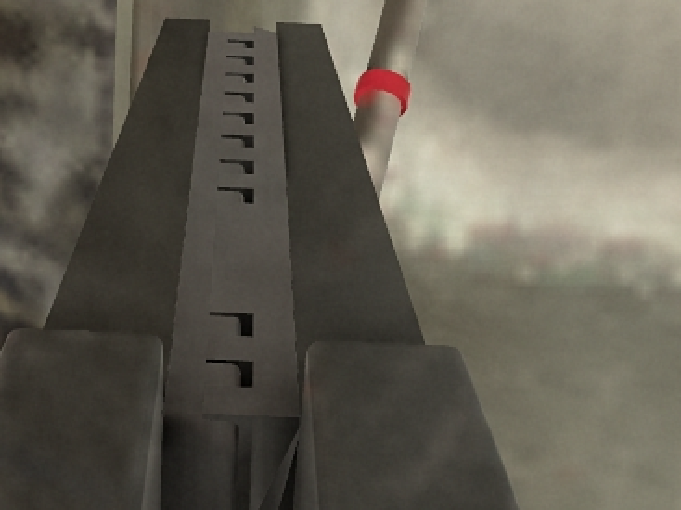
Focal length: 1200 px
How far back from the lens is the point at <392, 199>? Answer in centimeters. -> ~23.3 cm
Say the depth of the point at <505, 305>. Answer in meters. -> ~0.226 m
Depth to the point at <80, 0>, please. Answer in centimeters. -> ~11.1 cm
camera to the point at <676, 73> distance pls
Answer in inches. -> ~9.1 in
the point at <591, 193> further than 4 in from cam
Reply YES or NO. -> YES
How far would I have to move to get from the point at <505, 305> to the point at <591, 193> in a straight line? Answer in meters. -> ~0.030 m
